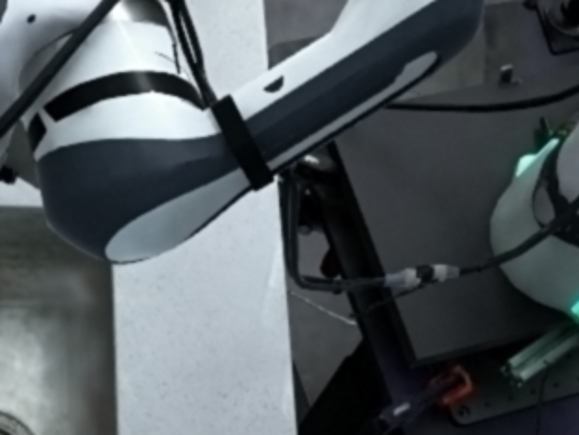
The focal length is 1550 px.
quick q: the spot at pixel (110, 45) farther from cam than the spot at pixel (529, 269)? no
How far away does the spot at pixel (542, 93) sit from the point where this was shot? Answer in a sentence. From where the picture was taken, the spot at pixel (542, 93) is about 1.59 metres away.
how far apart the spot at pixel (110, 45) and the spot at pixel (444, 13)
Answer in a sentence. The distance separating the spot at pixel (110, 45) and the spot at pixel (444, 13) is roughly 0.18 metres.
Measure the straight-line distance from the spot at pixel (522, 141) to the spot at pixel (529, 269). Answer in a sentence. The distance separating the spot at pixel (522, 141) and the spot at pixel (529, 269) is roughly 0.16 metres.
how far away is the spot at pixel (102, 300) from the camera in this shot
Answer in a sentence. Relative to the camera, the spot at pixel (102, 300) sits at a depth of 1.45 metres.
